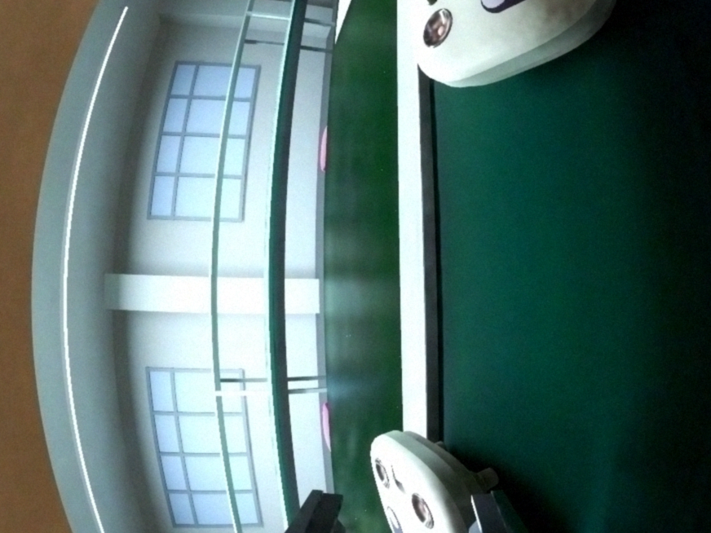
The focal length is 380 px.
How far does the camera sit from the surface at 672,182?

Somewhere near 8.2 centimetres.

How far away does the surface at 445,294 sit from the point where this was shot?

It's about 22.3 centimetres away.

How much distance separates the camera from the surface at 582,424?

Depth: 11.6 centimetres.

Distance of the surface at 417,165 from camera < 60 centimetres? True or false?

True

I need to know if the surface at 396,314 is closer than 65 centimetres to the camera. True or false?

True

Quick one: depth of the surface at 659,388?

Maybe 8.6 centimetres.

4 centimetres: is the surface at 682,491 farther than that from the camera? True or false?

True

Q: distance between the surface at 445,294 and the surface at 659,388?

~14.4 centimetres

